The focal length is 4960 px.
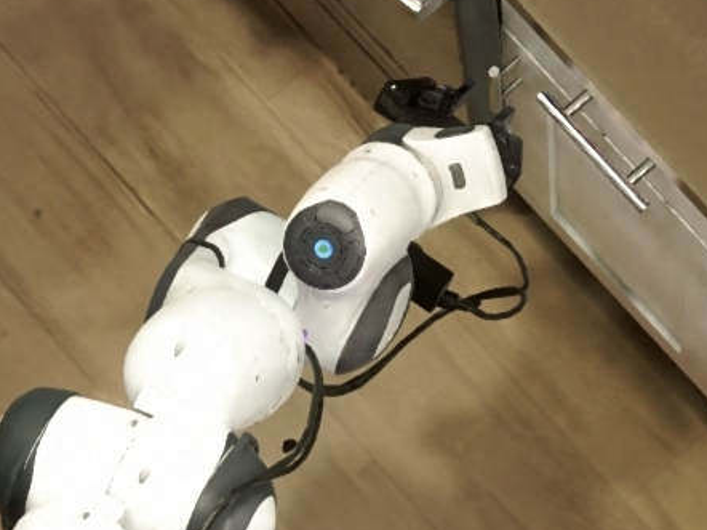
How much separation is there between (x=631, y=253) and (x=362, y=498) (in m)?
0.45

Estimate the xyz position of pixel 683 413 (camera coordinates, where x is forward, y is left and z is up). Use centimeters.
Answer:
(474.1, -31.6, -14.2)

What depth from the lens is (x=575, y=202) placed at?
4.48m

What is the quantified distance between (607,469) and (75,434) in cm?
122.6

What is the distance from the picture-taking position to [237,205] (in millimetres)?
3965

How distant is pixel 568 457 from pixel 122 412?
3.884 feet

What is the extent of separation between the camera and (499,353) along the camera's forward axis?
476.1cm

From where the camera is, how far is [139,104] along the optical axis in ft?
15.83

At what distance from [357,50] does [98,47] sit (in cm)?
30.1

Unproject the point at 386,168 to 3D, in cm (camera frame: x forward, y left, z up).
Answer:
(391.5, -2.6, 7.6)

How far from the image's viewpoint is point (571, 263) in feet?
15.67

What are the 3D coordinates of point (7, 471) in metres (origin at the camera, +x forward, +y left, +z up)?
(3.594, 0.251, -0.150)

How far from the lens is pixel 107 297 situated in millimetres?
4789

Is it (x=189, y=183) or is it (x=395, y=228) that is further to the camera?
(x=189, y=183)

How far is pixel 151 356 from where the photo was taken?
11.901 ft

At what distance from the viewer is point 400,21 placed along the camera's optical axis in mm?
4306

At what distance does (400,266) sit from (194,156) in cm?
90.9

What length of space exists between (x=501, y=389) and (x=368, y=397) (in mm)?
128

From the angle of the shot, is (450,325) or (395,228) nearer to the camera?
(395,228)

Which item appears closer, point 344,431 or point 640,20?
point 640,20

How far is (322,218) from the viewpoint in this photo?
3.86m
